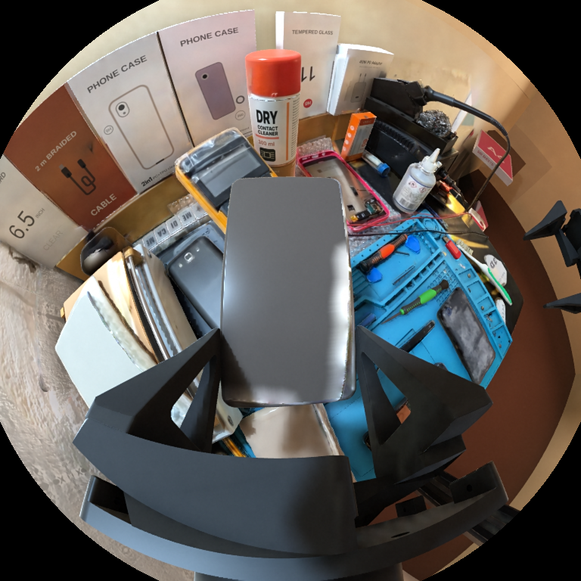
1. Say whether I should move up or down, in my camera's view, to point at the charger box located at (370, 60).
Up.
2. Which is nearer the fingertip pads, the white case box located at (138, 125) or the soldering iron stand located at (386, 105)?
The white case box.
3. tcp to the charger box located at (370, 60) along the approach axis, how far
246 mm.
4. Determine the left-right offset of the charger box located at (370, 60) from the fingertips.
131 mm right.
